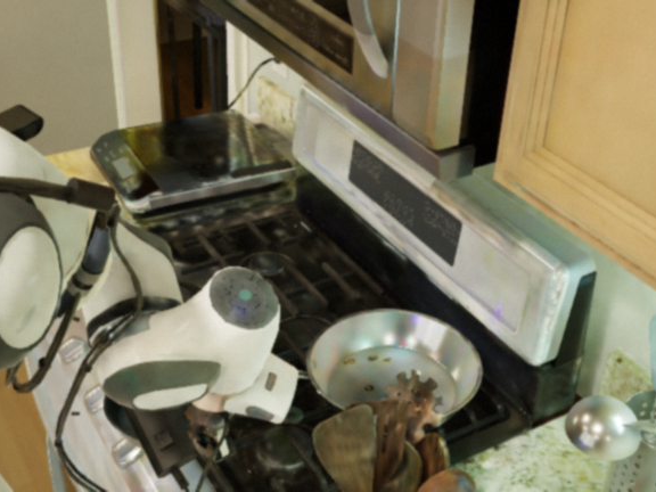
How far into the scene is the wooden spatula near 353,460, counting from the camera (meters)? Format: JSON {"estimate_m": 1.06}
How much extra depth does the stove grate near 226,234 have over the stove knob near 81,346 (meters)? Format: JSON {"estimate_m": 0.29}
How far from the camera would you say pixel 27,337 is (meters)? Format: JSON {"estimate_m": 0.53}
